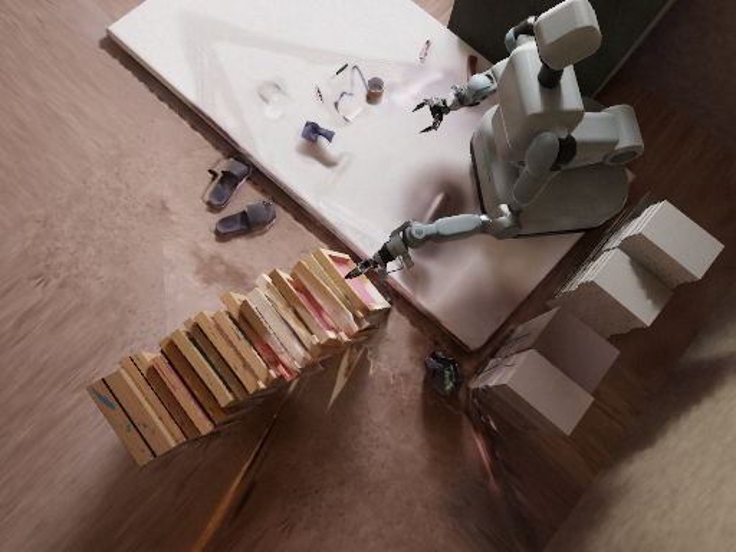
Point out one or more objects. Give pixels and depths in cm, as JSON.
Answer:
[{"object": "dark grey slipper", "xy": [260, 219], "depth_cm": 233.5}]

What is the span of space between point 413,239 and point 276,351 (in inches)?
24.09

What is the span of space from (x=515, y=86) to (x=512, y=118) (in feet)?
0.33

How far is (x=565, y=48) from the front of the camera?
1399 mm

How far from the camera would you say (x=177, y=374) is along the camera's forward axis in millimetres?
1795

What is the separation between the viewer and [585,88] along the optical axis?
2.34 meters

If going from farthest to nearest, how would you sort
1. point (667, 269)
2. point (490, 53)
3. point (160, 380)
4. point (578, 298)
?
point (490, 53), point (578, 298), point (667, 269), point (160, 380)

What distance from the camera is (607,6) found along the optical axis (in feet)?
6.50

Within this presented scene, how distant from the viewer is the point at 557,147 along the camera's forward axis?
1603mm

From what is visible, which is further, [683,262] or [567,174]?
[567,174]

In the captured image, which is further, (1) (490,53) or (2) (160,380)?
(1) (490,53)

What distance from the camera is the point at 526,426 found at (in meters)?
2.01

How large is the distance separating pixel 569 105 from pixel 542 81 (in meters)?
0.12

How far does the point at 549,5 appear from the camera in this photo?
7.060ft

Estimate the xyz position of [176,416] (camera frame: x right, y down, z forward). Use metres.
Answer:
(-0.641, 0.468, 1.731)

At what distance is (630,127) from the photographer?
2.01 m

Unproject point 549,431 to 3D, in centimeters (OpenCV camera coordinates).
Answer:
(64.4, 55.2, 183.5)

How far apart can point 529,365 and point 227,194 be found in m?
1.51
